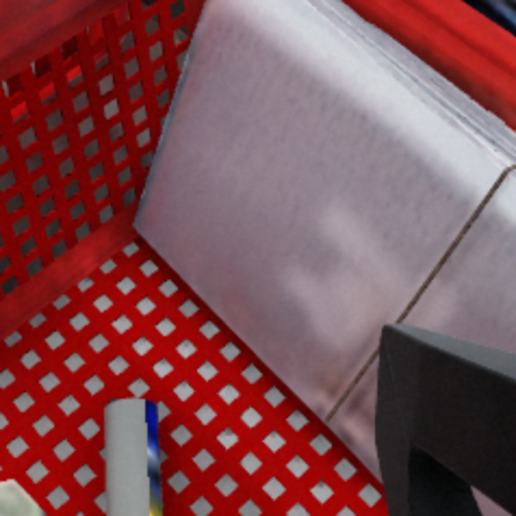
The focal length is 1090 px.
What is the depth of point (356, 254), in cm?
24.9
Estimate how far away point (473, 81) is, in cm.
23.3
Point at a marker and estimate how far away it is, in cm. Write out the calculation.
Location: (122, 480)
Edge pixels: (106, 465), (159, 464)
Size in the image = sqrt((159 - 106)^2 + (465 - 464)^2) = 53 px
Real size: about 1.2 cm
Depth = focal length * real size / size in the image = 1090 * 1.2 / 53 = 24.7 cm
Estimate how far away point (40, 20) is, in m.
0.239
